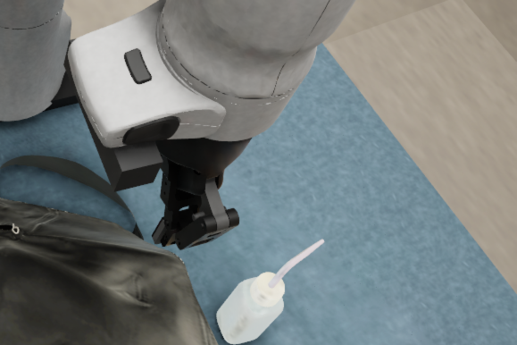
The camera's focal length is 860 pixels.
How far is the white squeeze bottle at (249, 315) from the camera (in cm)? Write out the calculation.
Actual size ~ 5.1 cm
Edge pixels: (228, 297), (265, 328)
Size in pixels = sqrt((265 - 228)**2 + (328 - 297)**2) = 48 px
Distance from the camera = focal length * actual size / size in pixels = 860 * 5.1 / 48 = 91.4 cm
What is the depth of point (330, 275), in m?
1.005
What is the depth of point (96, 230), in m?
0.920
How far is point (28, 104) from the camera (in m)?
0.979
